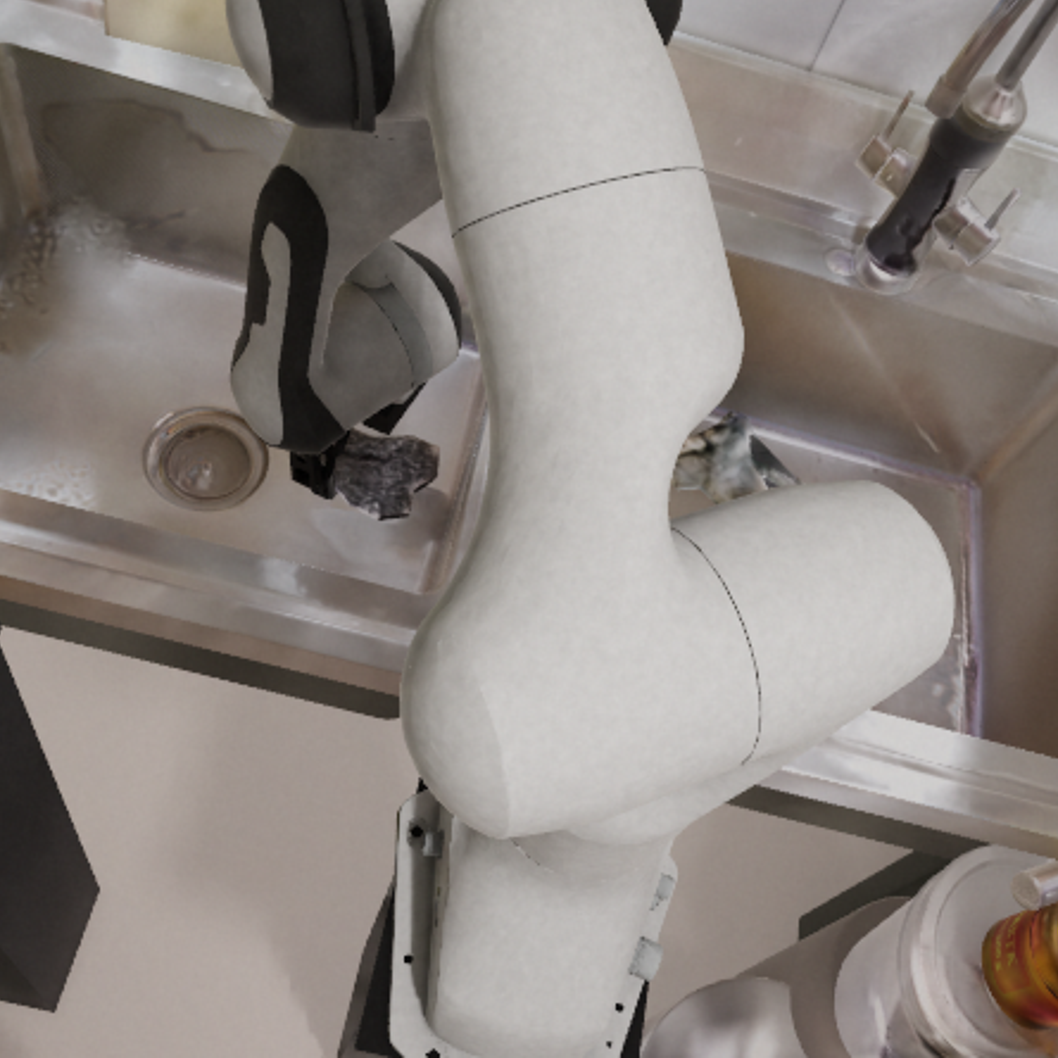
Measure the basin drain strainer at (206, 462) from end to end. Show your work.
Actual span ≈ 8.5 cm
Endpoints: (162, 462), (253, 462)
Span in pixels = 253 - 162 = 91 px
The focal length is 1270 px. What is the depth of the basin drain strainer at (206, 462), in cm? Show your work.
Distance from the camera = focal length × actual span / span in pixels = 1270 × 8.5 / 91 = 118.6 cm
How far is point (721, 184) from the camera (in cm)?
117.1
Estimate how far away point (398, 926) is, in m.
0.78
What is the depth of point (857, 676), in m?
0.53
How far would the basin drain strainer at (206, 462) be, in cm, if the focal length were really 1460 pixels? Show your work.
Distance from the camera = focal length × actual span / span in pixels = 1460 × 8.5 / 91 = 136.4 cm
